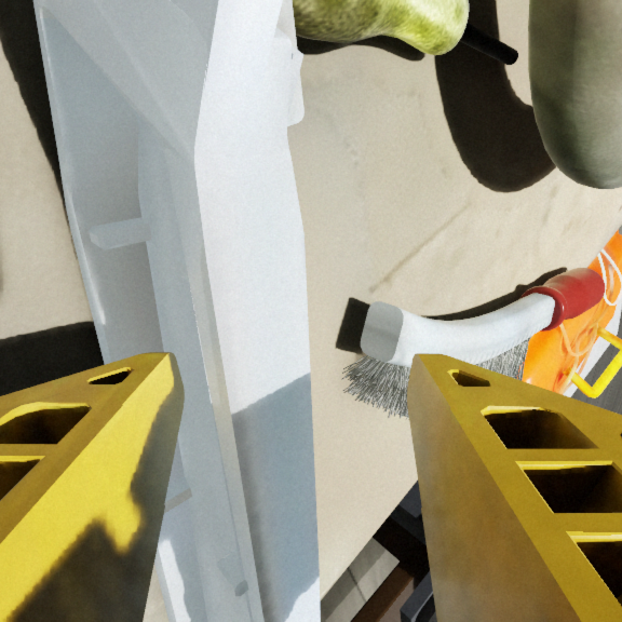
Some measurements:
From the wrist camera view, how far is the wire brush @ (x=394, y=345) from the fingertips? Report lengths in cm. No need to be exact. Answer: roughly 8 cm
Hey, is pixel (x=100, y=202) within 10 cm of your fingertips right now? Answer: yes
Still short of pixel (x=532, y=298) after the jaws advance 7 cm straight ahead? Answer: yes
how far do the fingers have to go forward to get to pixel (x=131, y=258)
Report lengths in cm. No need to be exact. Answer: roughly 3 cm
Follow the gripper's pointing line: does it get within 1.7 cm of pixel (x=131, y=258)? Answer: no
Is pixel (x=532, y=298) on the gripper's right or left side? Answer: right
